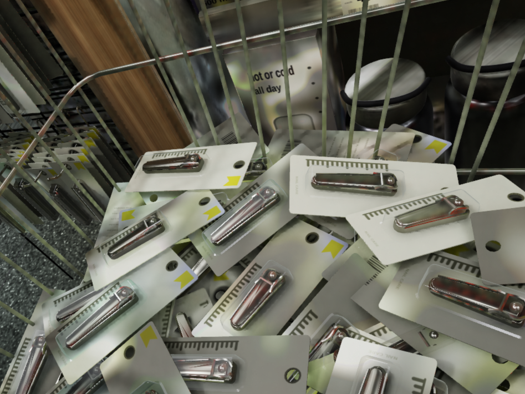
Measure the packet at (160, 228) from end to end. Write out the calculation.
Physical size ≈ 12.1 cm
Opposite edges: (89, 272), (214, 196)
Size in the image = √((214 − 89)² + (272 − 196)²) = 146 px
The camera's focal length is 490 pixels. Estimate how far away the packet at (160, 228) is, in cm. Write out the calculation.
Distance = focal length × physical size / size in the image = 490 × 12.1 / 146 = 40.6 cm
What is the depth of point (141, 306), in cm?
37.0
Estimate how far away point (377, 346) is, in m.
0.283
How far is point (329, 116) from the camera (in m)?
0.604
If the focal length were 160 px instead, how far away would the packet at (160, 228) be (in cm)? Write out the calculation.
Distance = focal length × physical size / size in the image = 160 × 12.1 / 146 = 13.3 cm
